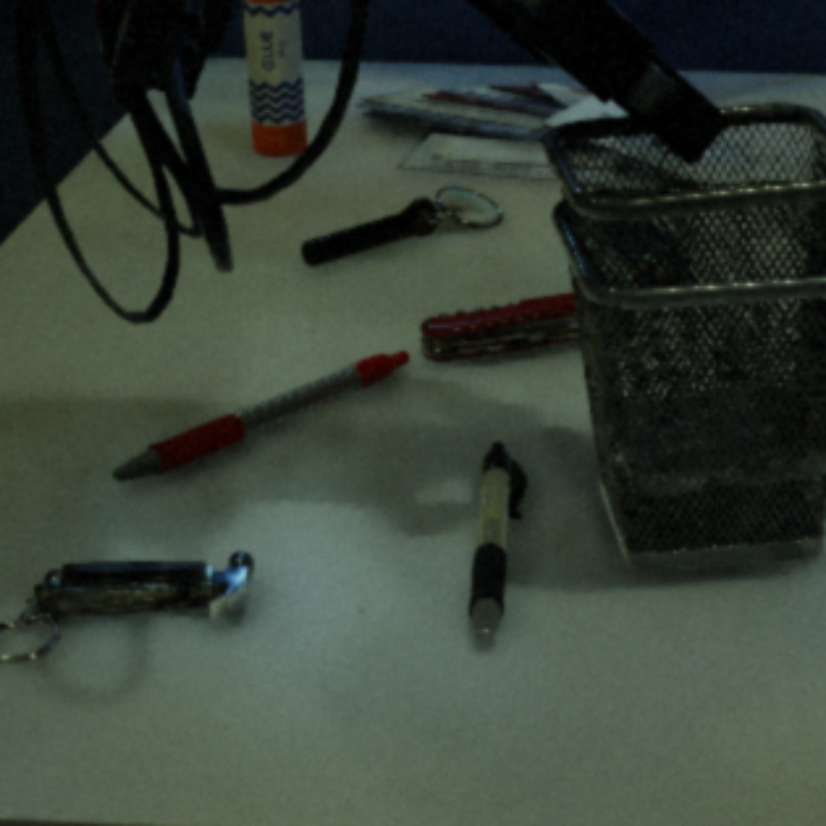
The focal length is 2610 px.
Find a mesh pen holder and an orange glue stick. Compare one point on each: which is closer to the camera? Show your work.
Mesh pen holder: pixel (643, 541), depth ≈ 90.4 cm
Orange glue stick: pixel (279, 87), depth ≈ 126.9 cm
Compare the depths: 90.4 < 126.9
Closer: mesh pen holder
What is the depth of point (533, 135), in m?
1.30
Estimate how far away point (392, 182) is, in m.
1.25
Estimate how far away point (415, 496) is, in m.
0.94
